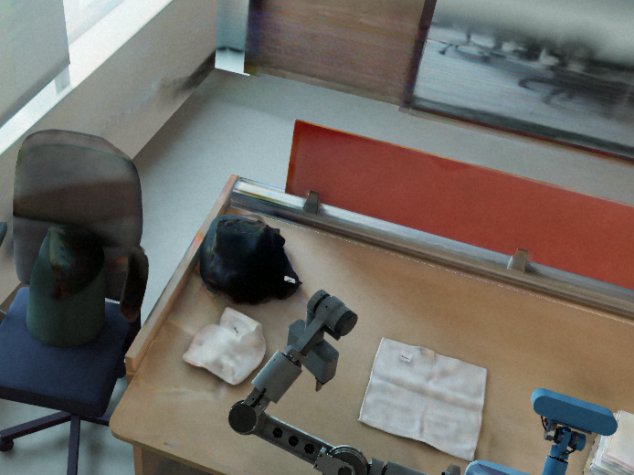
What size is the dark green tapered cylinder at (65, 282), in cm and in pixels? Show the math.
True span ≈ 39.1 cm
Edges: (64, 347), (66, 226)
Span in pixels = √((66 − 64)² + (347 − 226)²) = 121 px
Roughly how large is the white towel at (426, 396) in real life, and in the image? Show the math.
True span ≈ 31.0 cm
Edges: (370, 377), (482, 416)
Span in pixels = √((482 − 370)² + (416 − 377)²) = 119 px
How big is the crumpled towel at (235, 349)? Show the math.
True span ≈ 20.0 cm
Edges: (200, 330), (260, 362)
Span in pixels = √((260 − 200)² + (362 − 330)²) = 68 px
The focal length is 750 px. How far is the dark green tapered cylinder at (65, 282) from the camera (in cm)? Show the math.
Depth = focal length × true span / span in pixels = 750 × 39.1 / 121 = 242.4 cm
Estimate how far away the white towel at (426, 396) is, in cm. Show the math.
Depth = focal length × true span / span in pixels = 750 × 31.0 / 119 = 195.4 cm
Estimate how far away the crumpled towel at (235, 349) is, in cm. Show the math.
Depth = focal length × true span / span in pixels = 750 × 20.0 / 68 = 220.6 cm
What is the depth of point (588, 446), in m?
1.97
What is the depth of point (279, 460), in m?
1.91
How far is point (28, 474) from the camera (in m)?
2.63
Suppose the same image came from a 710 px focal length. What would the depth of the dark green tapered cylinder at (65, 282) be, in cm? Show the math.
Depth = focal length × true span / span in pixels = 710 × 39.1 / 121 = 229.4 cm
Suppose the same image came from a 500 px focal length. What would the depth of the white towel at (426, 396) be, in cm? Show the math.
Depth = focal length × true span / span in pixels = 500 × 31.0 / 119 = 130.3 cm
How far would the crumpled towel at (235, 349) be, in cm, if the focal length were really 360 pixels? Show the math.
Depth = focal length × true span / span in pixels = 360 × 20.0 / 68 = 105.9 cm
